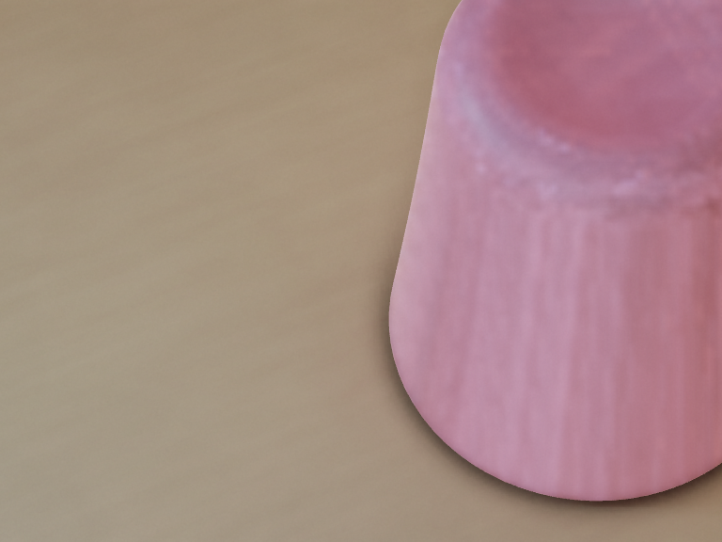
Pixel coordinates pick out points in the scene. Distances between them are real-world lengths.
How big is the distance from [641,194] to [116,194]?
136mm

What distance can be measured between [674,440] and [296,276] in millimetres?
82

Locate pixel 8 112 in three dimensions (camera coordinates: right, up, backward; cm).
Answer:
(-7.1, 3.2, -41.0)

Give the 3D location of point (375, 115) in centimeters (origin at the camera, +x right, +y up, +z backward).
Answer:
(0.3, 3.1, -40.5)

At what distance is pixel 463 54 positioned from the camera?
308 millimetres

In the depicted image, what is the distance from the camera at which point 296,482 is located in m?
0.36

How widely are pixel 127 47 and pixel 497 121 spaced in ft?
0.45

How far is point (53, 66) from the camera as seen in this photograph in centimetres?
41.5

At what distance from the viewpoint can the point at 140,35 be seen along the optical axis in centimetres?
41.8

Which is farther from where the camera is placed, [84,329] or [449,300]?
[84,329]

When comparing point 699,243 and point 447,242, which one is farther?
point 447,242

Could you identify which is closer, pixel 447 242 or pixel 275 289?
pixel 447 242

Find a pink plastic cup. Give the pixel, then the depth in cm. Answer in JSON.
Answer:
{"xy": [562, 365], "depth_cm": 32.8}

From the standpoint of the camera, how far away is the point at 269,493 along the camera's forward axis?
0.36 m

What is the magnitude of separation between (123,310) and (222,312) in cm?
1.9

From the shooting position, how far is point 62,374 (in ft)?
1.24

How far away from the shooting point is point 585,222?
11.76 inches

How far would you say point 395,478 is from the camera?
14.31 inches
